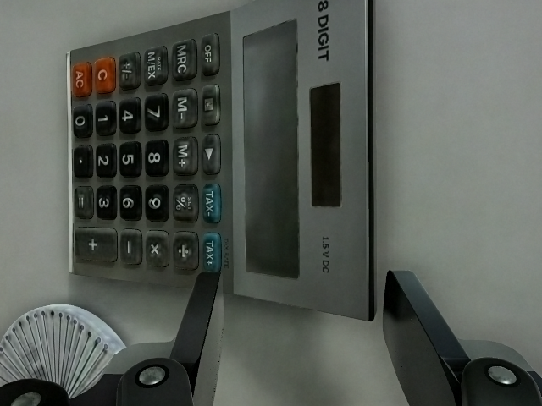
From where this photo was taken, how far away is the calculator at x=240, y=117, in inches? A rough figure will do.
6 in.
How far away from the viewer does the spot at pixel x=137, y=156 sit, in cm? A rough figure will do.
17 cm.
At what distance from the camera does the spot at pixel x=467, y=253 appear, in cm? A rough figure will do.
13 cm.
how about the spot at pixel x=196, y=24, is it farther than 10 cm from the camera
Yes.
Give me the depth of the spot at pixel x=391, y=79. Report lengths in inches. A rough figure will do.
6 in.
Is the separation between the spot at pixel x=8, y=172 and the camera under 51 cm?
Yes.
